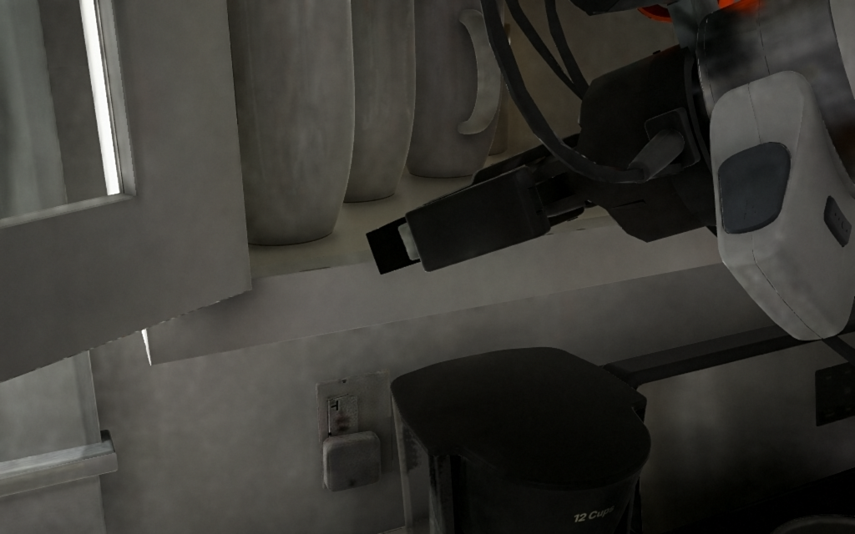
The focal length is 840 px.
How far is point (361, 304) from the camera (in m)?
0.460
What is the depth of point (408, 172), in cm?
68.0
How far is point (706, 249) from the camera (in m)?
0.548
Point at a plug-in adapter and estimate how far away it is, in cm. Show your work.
Location: (363, 462)
Endpoints: (324, 465), (380, 457)
Apparent size = sqrt((380 - 324)^2 + (465 - 457)^2) = 57 px
Actual size ≈ 5.8 cm
Distance from the camera = focal length * actual size / apparent size = 840 * 5.8 / 57 = 85.5 cm
